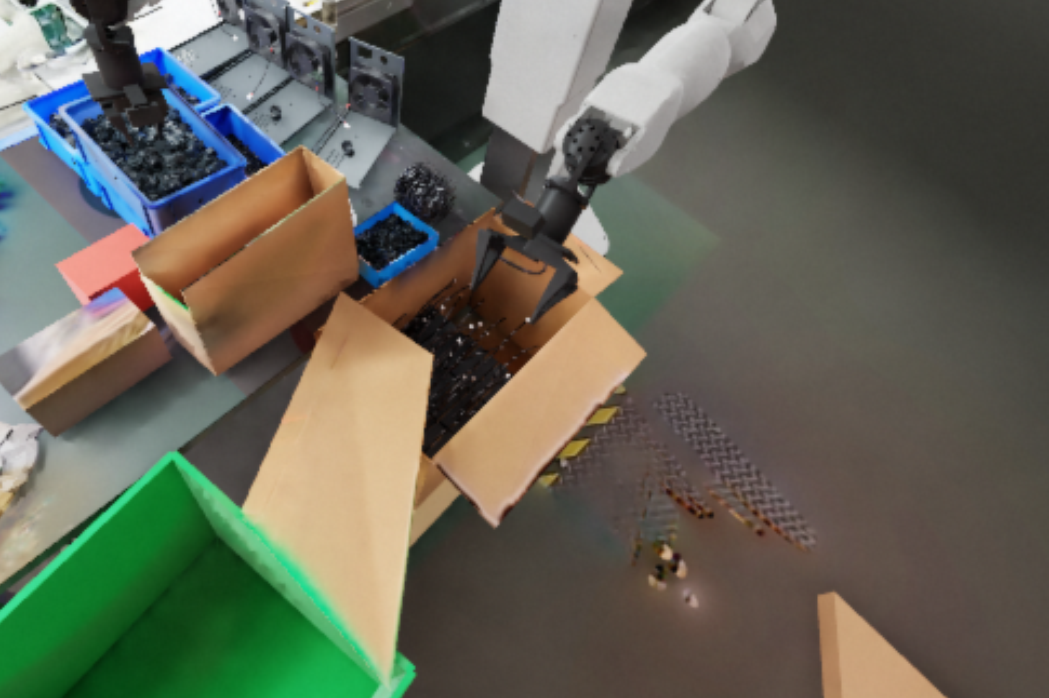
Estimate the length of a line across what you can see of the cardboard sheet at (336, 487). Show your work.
True size: about 23.1 cm
Opposite edges: (256, 477), (415, 497)
Apparent size = sqrt((415 - 256)^2 + (497 - 477)^2) = 160 px
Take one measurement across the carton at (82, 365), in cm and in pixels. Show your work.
True size: about 13.4 cm
Opposite edges: (54, 322), (107, 401)
Apparent size = sqrt((107 - 54)^2 + (401 - 322)^2) = 95 px
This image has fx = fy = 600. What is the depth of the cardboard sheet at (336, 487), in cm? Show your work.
Depth = focal length * true size / apparent size = 600 * 23.1 / 160 = 86.6 cm
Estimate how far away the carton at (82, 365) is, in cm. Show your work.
Depth = focal length * true size / apparent size = 600 * 13.4 / 95 = 84.6 cm
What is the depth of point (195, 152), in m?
1.020
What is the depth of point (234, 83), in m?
1.282
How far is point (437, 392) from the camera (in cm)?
114.1
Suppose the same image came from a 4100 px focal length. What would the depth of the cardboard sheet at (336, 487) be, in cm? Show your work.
Depth = focal length * true size / apparent size = 4100 * 23.1 / 160 = 591.9 cm
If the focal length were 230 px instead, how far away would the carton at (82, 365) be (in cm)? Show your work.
Depth = focal length * true size / apparent size = 230 * 13.4 / 95 = 32.4 cm
